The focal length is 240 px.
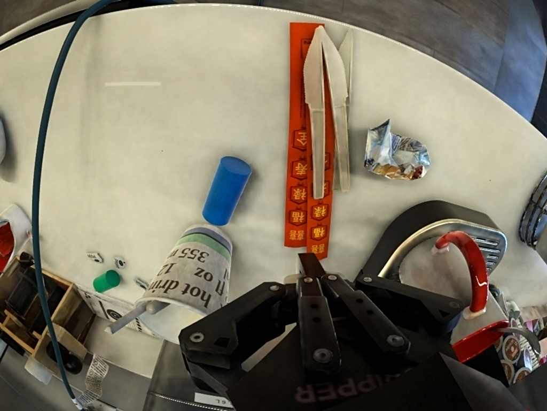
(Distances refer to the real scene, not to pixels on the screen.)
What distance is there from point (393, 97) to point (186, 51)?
0.600ft

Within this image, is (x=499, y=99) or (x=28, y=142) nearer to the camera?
(x=499, y=99)

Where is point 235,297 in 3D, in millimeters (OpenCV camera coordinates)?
(-57, 136, 338)

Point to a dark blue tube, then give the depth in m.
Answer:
[36,207], 0.158 m

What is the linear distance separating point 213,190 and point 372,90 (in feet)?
0.539

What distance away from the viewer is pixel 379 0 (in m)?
0.687

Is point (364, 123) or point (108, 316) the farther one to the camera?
point (108, 316)

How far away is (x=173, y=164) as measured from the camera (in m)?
0.225

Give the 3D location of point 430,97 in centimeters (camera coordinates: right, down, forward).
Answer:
(14.4, -9.9, 17.3)

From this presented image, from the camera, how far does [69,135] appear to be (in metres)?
0.206

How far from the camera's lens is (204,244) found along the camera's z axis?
23.2cm

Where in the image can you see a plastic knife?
(313, 97)

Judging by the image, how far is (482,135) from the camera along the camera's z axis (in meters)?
0.183

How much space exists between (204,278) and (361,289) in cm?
13.7

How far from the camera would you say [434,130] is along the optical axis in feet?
0.623

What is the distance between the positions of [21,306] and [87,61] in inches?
23.16

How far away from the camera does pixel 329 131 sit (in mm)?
195

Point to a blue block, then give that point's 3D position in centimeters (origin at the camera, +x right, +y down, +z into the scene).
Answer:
(216, 210), at (-5.2, 0.5, 21.6)

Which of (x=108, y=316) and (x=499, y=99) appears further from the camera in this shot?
(x=108, y=316)

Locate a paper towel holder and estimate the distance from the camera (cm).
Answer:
[544,211], 18.7 cm

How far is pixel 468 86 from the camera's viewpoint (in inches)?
6.30
